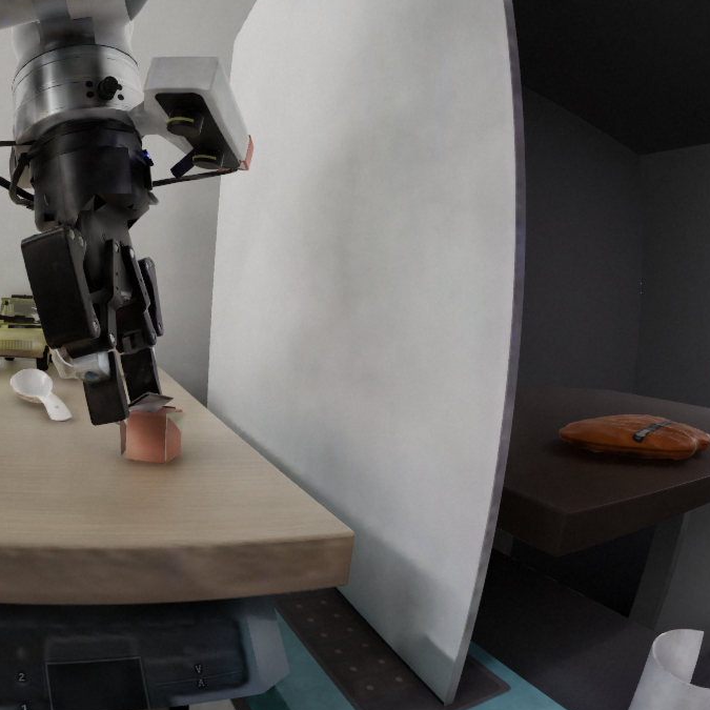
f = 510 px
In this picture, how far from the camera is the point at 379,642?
311 mm
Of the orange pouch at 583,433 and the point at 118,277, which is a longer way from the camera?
the orange pouch at 583,433
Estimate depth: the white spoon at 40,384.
438 mm
